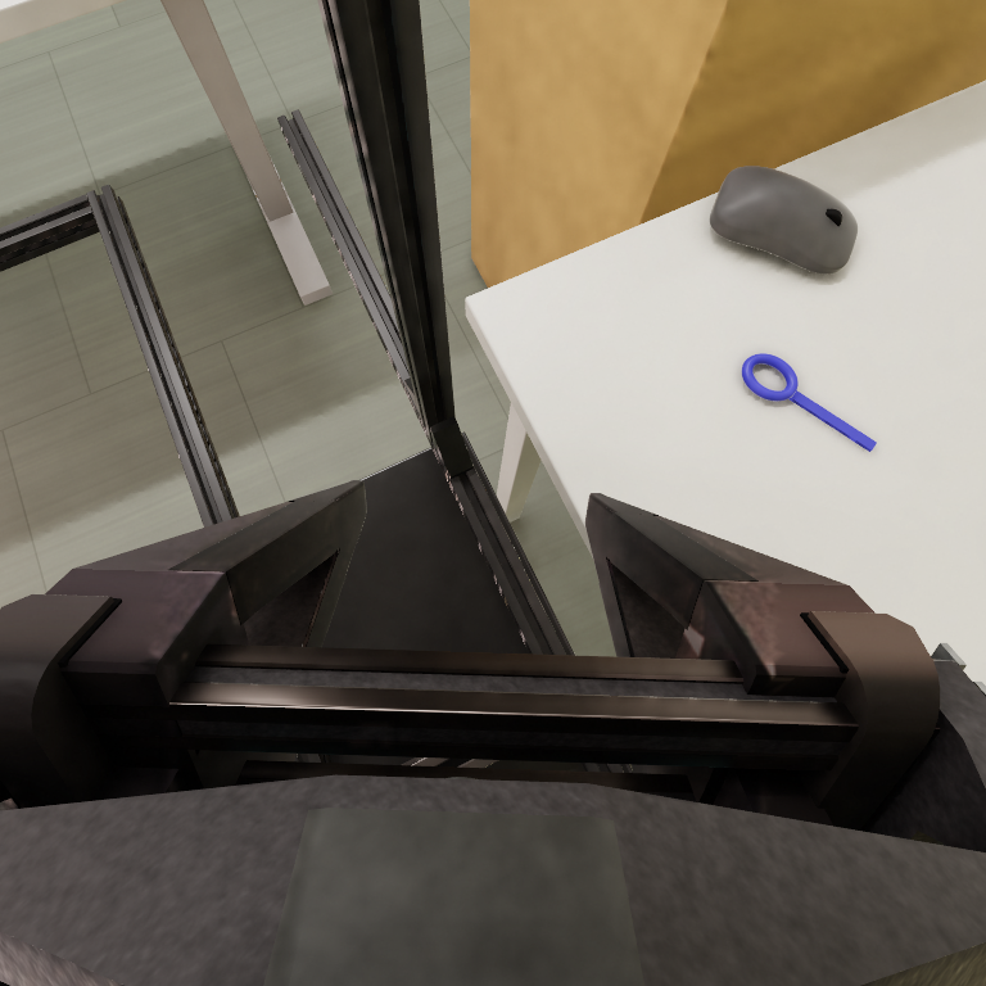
- What's the physical length of the mouse located at <783, 206>? [cm] A rough figure will do. Digits only.
= 11
